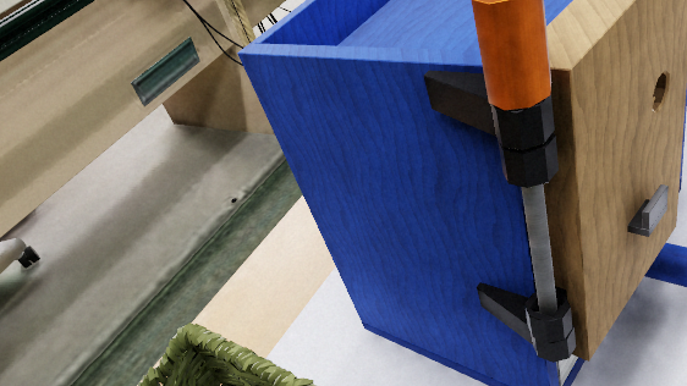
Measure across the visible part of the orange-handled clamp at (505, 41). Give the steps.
Actual size: about 1.5 cm
Opposite edges: (479, 44), (547, 37)
Apparent size = sqrt((547 - 479)^2 + (44 - 37)^2) = 68 px
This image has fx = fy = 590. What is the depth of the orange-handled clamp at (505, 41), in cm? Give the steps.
Distance = focal length * actual size / apparent size = 590 * 1.5 / 68 = 13.0 cm
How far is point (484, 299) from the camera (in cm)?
23.6
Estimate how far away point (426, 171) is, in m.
0.211
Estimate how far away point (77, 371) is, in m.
1.361
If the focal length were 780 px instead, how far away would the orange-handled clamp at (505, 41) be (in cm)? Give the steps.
Distance = focal length * actual size / apparent size = 780 * 1.5 / 68 = 17.2 cm
